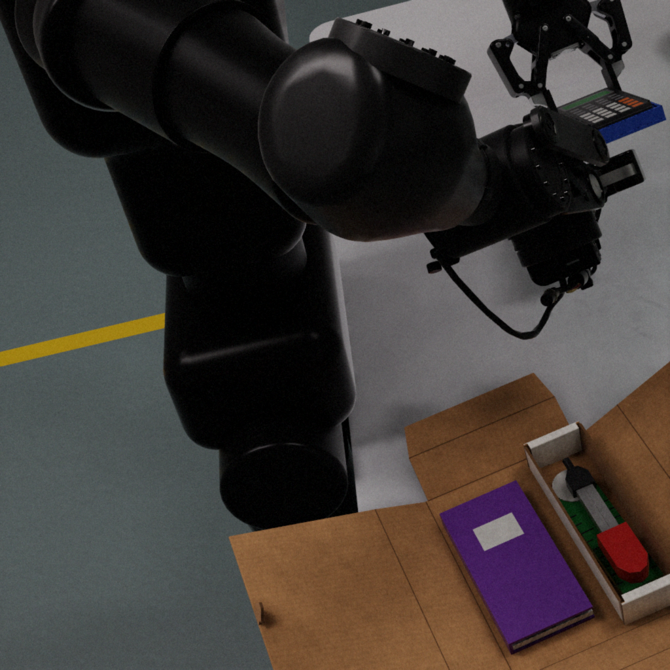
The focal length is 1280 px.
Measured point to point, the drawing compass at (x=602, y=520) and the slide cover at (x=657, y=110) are 0.383 meters apart.
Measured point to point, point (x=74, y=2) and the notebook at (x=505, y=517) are 0.599 meters apart.
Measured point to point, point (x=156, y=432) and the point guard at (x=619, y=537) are 1.453 meters apart.
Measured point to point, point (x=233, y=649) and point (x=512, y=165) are 1.442 meters apart.
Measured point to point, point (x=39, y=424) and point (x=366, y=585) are 1.537 meters apart.
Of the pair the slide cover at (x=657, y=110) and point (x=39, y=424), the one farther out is point (x=39, y=424).
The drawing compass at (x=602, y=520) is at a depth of 1.099 meters.
